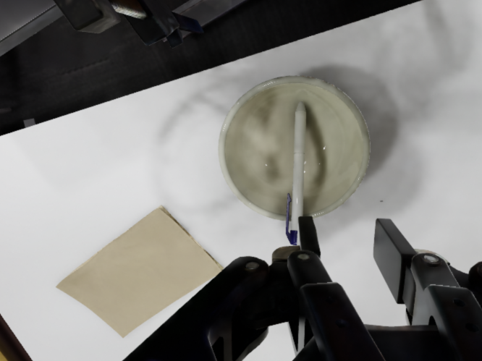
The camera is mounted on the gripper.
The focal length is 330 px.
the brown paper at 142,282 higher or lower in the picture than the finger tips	lower
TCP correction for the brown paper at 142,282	19.6 cm to the left, 16.0 cm down
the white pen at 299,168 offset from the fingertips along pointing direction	13.6 cm
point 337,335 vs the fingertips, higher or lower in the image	lower
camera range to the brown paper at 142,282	39.4 cm
